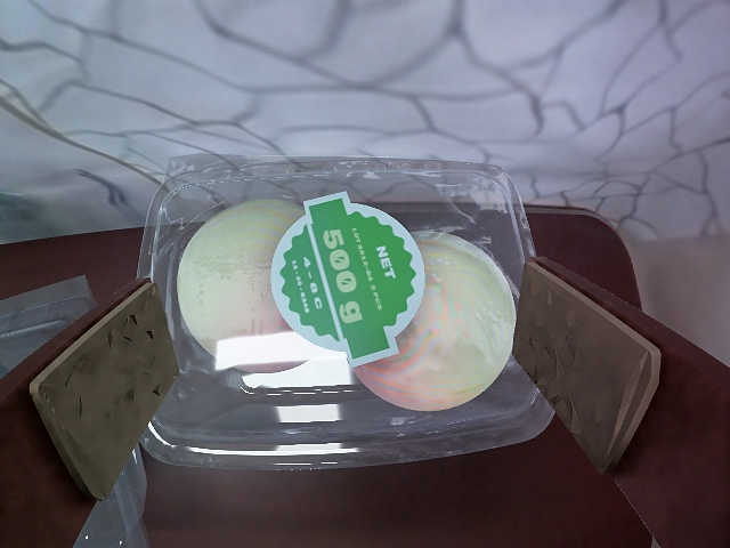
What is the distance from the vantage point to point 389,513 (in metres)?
0.168

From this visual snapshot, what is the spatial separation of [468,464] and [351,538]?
0.076m

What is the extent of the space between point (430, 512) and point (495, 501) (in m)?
0.039

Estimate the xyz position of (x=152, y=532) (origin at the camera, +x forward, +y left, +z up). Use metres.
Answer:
(0.152, 0.125, -0.151)

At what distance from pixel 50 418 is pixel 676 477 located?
0.260ft

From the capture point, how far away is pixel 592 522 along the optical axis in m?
0.167

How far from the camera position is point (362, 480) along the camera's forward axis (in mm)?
173

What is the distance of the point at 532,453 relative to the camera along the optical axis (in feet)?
0.595

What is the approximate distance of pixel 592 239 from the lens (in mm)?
226

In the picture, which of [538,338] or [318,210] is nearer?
[538,338]

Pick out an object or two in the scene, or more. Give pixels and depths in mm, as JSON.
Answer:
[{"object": "green round label", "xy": [350, 266], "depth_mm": 119}]

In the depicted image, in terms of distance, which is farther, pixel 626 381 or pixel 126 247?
pixel 126 247

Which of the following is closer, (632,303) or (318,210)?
(318,210)

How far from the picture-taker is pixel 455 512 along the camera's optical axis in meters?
0.170

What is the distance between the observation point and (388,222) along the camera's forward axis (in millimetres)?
125

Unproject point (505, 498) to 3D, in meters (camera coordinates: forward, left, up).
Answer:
(0.173, -0.081, -0.129)

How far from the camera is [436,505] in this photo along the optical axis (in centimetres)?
17.1

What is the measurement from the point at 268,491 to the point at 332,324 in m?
0.121
